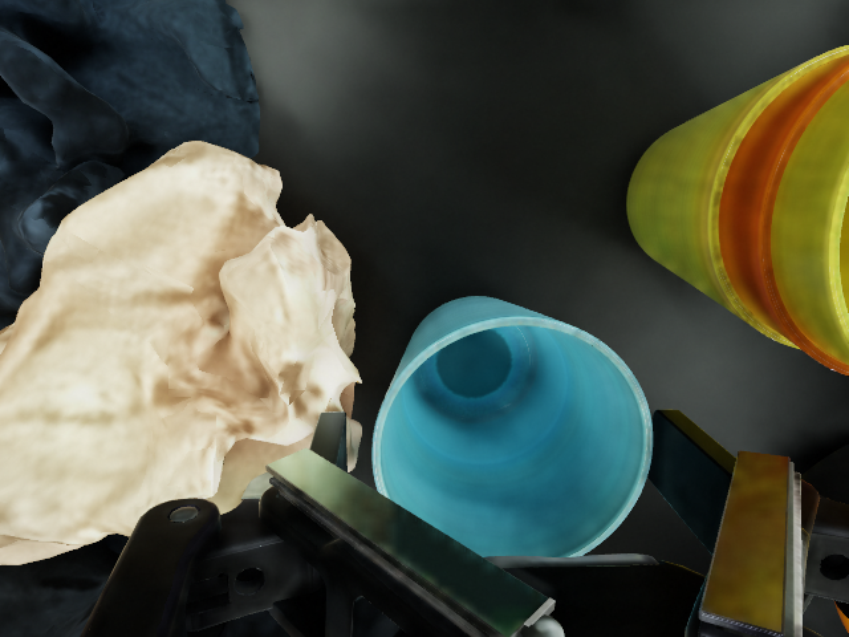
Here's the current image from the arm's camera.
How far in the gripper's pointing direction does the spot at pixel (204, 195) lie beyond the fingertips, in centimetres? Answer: The approach depth from the fingertips to the spot at pixel (204, 195) is about 2.5cm.
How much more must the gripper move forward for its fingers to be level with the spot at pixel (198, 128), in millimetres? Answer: Measured along the approach axis, the fingertips are short of the spot at pixel (198, 128) by 62mm.
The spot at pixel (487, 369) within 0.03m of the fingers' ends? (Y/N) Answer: N
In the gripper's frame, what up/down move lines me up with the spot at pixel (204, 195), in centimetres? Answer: The gripper's vertical error to the spot at pixel (204, 195), expressed in its own frame, is 6.7cm up.
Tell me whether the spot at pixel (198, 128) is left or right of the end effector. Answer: The side of the gripper that the spot at pixel (198, 128) is on is the left.
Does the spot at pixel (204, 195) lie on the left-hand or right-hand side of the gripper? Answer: Compared with the jaws, the spot at pixel (204, 195) is off to the left.
